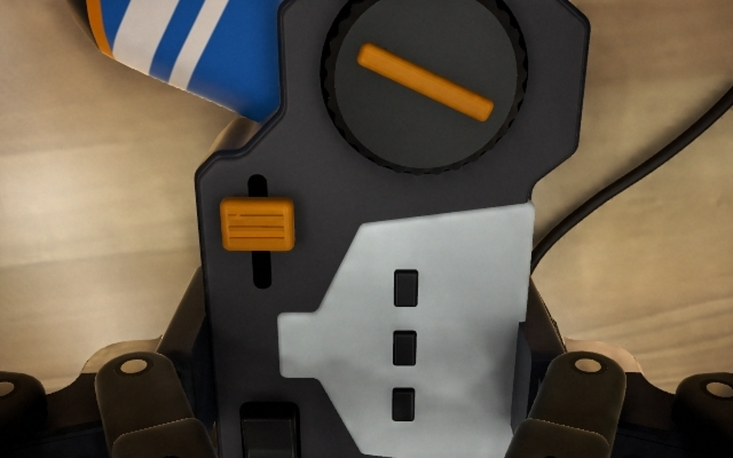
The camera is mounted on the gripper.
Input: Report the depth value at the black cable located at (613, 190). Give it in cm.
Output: 17.9cm
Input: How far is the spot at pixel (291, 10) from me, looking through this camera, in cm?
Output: 12.4cm
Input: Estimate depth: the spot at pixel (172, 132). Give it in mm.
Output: 178mm
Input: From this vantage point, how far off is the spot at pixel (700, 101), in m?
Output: 0.175m
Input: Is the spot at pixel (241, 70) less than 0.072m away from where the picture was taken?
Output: no
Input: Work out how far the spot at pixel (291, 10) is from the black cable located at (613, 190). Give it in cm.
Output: 9.0cm
